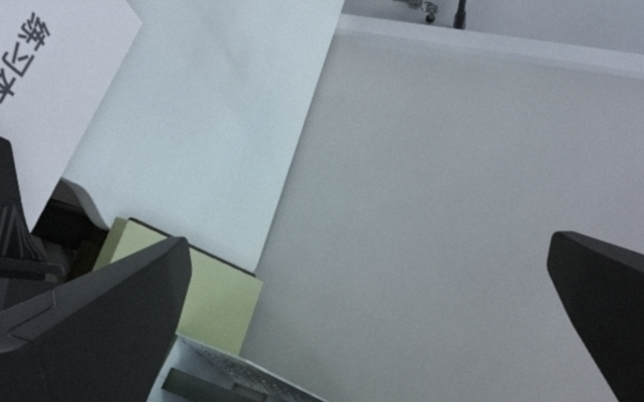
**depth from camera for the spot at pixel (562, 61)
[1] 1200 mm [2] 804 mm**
[2] 804 mm

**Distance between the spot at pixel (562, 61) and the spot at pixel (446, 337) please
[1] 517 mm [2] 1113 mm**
[1] 517 mm

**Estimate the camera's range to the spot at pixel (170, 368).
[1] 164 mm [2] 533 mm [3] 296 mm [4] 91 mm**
[2] 533 mm

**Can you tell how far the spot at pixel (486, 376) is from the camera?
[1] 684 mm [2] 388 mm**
[1] 684 mm

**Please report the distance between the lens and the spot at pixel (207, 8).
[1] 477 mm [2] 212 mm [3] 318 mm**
[1] 477 mm

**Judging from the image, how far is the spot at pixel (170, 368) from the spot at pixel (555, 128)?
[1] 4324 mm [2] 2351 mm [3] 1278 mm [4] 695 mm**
[4] 695 mm

